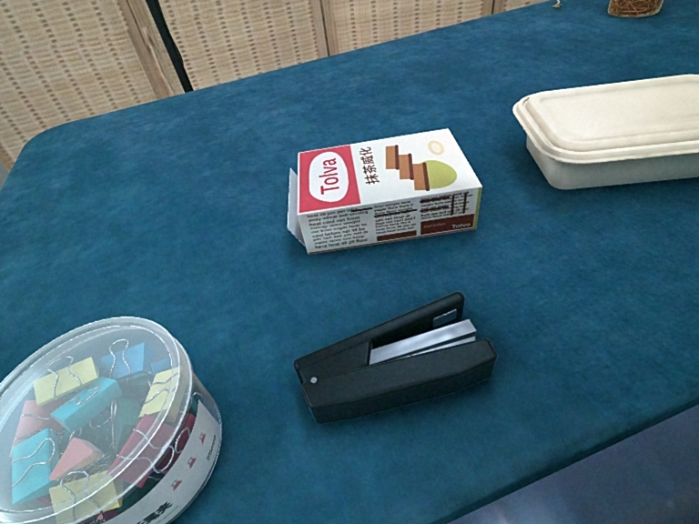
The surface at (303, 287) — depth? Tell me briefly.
The surface at (303, 287) is at a depth of 31.6 centimetres.
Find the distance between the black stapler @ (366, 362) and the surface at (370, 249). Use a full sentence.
The real-world distance between the black stapler @ (366, 362) and the surface at (370, 249) is approximately 12.8 centimetres.
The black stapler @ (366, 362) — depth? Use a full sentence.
In camera coordinates, the black stapler @ (366, 362) has a depth of 23.2 centimetres.
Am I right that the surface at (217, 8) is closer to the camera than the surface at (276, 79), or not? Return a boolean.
False
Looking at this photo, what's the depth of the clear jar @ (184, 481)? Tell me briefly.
The depth of the clear jar @ (184, 481) is 20.0 centimetres.
